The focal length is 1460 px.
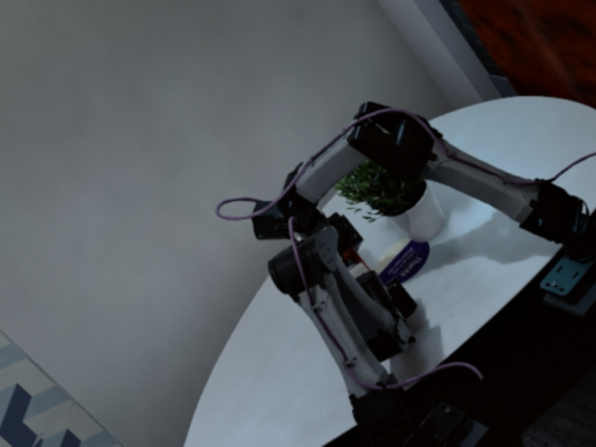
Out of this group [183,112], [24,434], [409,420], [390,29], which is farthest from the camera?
[390,29]

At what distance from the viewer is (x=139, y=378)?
3.018m

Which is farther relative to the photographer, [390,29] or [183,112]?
[390,29]

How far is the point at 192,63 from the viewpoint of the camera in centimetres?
295.5

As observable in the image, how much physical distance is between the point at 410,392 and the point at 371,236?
0.466 metres

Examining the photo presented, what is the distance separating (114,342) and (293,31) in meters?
0.752

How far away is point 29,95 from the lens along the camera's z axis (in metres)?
2.770

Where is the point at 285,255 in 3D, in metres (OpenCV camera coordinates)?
(-0.020, 0.051, 2.312)

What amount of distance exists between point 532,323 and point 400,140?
718mm

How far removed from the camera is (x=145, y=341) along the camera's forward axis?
3.011 meters

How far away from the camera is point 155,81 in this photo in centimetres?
291.5

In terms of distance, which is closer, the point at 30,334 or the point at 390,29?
the point at 30,334

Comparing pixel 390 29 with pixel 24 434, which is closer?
pixel 24 434

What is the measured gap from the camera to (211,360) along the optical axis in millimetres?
3111

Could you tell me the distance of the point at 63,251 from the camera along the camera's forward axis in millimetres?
2869

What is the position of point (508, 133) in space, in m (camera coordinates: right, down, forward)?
(0.421, -0.180, 2.917)

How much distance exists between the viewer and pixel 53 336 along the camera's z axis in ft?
9.483

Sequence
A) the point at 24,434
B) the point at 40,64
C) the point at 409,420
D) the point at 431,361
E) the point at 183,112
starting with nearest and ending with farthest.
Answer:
the point at 24,434 < the point at 409,420 < the point at 431,361 < the point at 40,64 < the point at 183,112

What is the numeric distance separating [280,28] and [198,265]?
1.727ft

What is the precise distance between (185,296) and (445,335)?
2.195ft

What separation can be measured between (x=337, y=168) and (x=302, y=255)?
0.761 ft

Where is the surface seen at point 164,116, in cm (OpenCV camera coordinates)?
(-26.9, -21.6, 294.1)

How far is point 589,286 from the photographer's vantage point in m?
2.468
